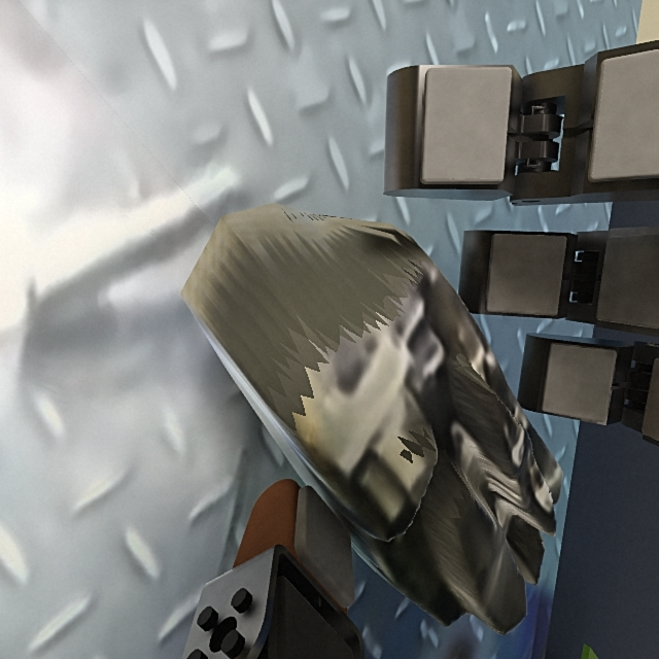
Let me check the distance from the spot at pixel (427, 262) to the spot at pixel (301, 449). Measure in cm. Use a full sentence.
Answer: As the crow flies, the spot at pixel (427, 262) to the spot at pixel (301, 449) is 6.5cm.
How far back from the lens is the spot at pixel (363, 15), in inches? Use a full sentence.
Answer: Seen from the camera, the spot at pixel (363, 15) lies at a depth of 8.5in.
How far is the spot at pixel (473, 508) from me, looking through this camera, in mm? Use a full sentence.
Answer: From the viewpoint of this photo, the spot at pixel (473, 508) is 124mm away.
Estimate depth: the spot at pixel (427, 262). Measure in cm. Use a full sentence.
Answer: Seen from the camera, the spot at pixel (427, 262) lies at a depth of 12.8cm.
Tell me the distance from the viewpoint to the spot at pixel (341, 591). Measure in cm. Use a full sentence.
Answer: The distance between the lens and the spot at pixel (341, 591) is 10.3cm.
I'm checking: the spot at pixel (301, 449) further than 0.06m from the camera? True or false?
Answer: True
